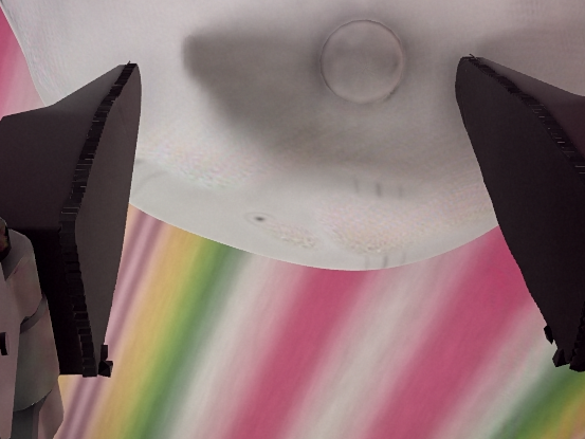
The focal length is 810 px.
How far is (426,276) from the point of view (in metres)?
0.303

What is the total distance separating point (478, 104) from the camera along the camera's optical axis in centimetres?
12.5

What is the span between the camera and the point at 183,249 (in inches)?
11.77

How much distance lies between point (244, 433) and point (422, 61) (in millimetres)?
226

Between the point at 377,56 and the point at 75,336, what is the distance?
80 millimetres

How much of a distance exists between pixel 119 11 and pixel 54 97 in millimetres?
34

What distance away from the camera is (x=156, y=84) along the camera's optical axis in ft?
0.509

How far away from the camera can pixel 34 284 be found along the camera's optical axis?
7.5cm

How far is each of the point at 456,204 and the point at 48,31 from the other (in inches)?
3.70

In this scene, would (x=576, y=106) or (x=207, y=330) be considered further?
(x=207, y=330)

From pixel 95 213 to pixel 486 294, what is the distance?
237 mm

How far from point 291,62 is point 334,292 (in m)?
0.168

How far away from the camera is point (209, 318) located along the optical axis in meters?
0.312

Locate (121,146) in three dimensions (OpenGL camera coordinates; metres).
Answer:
(-0.024, 0.010, -0.111)

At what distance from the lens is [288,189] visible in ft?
0.567

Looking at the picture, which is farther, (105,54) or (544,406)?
(544,406)

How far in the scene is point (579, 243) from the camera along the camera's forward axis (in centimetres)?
9.0

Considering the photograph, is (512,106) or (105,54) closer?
(512,106)

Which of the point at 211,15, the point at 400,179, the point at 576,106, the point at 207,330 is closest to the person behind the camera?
the point at 576,106

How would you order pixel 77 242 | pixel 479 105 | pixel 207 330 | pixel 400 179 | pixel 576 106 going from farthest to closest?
1. pixel 207 330
2. pixel 400 179
3. pixel 479 105
4. pixel 576 106
5. pixel 77 242

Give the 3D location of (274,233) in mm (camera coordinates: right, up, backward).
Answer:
(-4, -3, -192)

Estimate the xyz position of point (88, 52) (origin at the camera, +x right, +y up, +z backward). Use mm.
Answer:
(-41, 33, -158)

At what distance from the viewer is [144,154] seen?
166 mm
